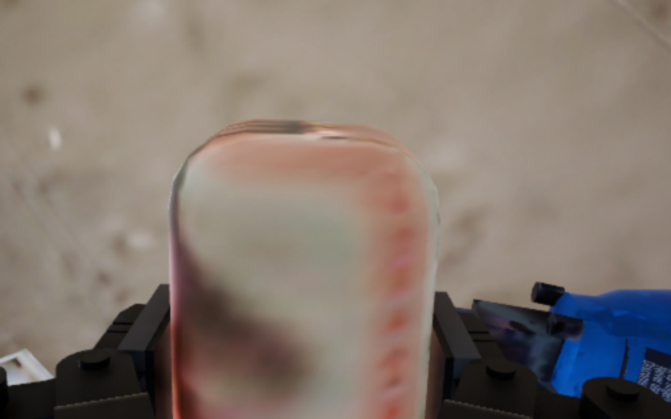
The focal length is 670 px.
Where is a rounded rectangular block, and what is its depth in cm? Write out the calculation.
Pixel: (282, 236)
Edges: (169, 268), (436, 268)
Size in pixels = 436 - 169 = 267 px
Real size: about 4.8 cm
Distance from the camera = focal length * real size / size in pixels = 670 * 4.8 / 267 = 12.0 cm
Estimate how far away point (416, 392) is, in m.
0.126
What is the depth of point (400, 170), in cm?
11.7
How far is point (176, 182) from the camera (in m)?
0.119
